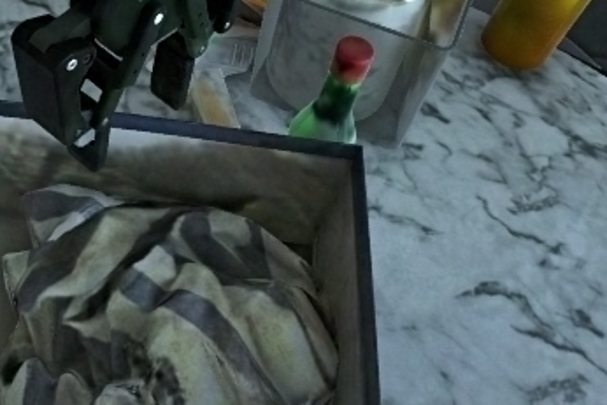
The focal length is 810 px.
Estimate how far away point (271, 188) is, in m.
0.57
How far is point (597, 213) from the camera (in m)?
0.69
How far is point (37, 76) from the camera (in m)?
0.33
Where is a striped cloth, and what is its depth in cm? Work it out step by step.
Position in the image: (137, 314)
Edges: (3, 348), (333, 397)
Size in pixels = √((333 − 3)² + (397 − 348)²) = 334 px
Actual size ≈ 21.0 cm
Distance = focal length × actual size ÷ size in pixels = 810 × 21.0 ÷ 334 = 50.9 cm
